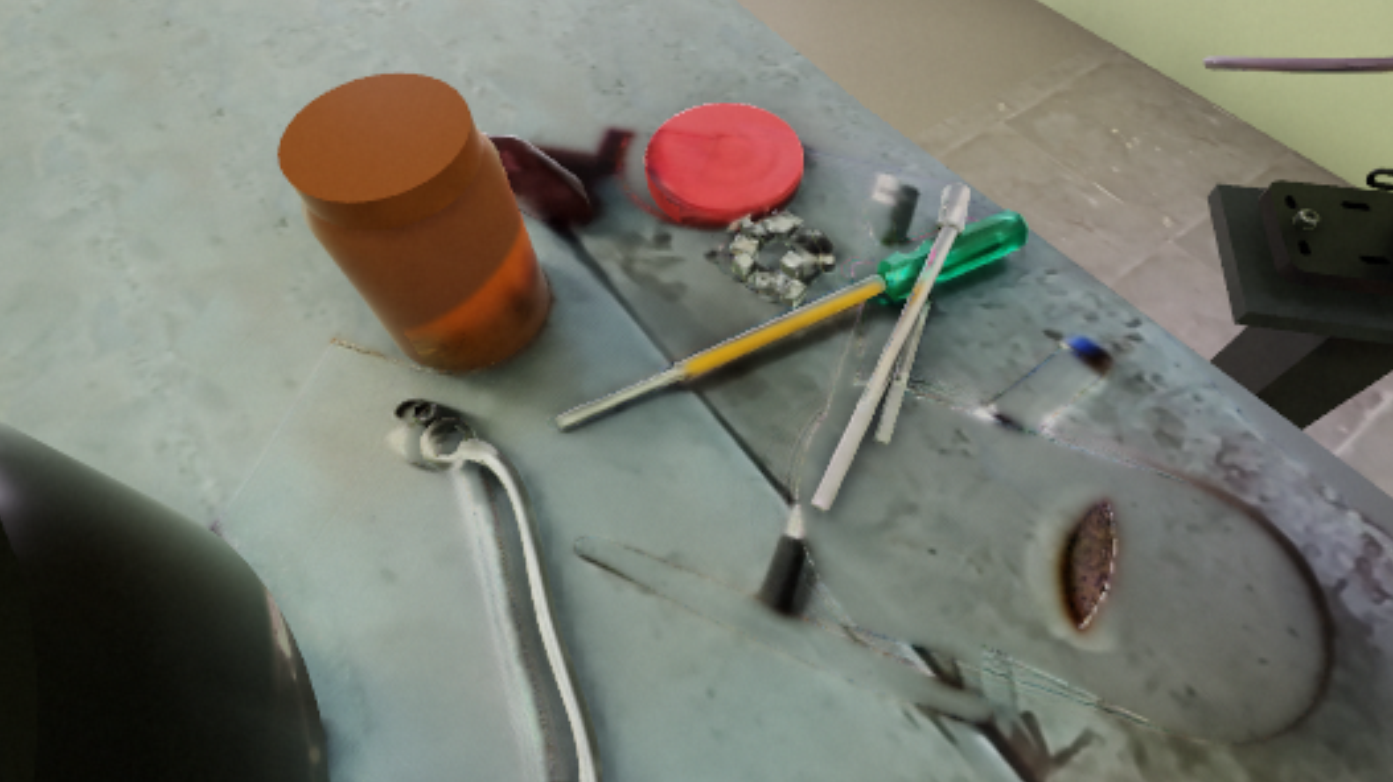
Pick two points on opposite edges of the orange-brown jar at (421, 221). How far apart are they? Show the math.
Real size ~ 8.9 cm
Opposite edges: (336, 264), (506, 179)
Size in the image = sqrt((506 - 336)**2 + (264 - 179)**2) = 190 px
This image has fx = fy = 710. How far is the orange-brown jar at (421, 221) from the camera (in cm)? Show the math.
Distance from the camera = focal length * real size / size in the image = 710 * 8.9 / 190 = 33.3 cm
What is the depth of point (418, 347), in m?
0.38
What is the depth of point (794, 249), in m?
0.45
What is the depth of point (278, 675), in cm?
26.4
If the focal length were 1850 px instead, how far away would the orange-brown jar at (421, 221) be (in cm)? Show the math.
Distance from the camera = focal length * real size / size in the image = 1850 * 8.9 / 190 = 86.7 cm
